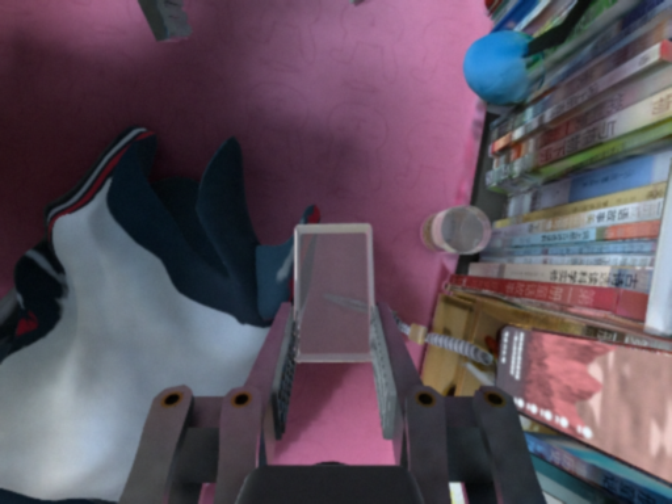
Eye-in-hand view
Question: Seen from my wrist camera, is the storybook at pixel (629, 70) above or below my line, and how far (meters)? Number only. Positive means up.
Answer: 0.126

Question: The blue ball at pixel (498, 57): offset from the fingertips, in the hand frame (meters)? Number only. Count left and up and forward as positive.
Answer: -0.160, 0.149, 0.236

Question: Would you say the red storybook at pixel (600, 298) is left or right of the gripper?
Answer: right

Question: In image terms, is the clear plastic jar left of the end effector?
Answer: Nope

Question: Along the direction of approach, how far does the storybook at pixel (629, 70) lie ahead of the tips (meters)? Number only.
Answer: 0.141

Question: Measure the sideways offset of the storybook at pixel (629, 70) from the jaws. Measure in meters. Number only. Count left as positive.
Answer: -0.217

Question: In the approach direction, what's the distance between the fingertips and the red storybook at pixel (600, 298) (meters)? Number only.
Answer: 0.041

